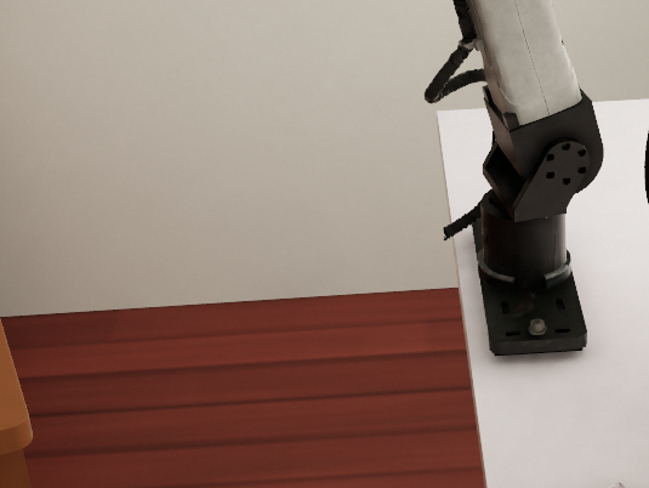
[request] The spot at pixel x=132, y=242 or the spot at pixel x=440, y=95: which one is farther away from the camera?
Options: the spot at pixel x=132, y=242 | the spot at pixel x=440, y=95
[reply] the spot at pixel x=132, y=242
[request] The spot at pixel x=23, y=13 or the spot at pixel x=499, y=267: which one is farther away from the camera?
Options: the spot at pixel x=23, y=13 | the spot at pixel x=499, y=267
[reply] the spot at pixel x=23, y=13
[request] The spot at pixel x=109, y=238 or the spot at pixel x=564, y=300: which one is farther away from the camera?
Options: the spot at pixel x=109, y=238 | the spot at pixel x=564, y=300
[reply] the spot at pixel x=109, y=238
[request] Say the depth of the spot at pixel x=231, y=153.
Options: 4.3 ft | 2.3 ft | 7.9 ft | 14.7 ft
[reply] 7.9 ft
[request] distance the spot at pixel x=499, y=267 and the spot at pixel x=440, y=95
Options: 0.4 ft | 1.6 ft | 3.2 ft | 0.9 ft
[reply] 0.4 ft
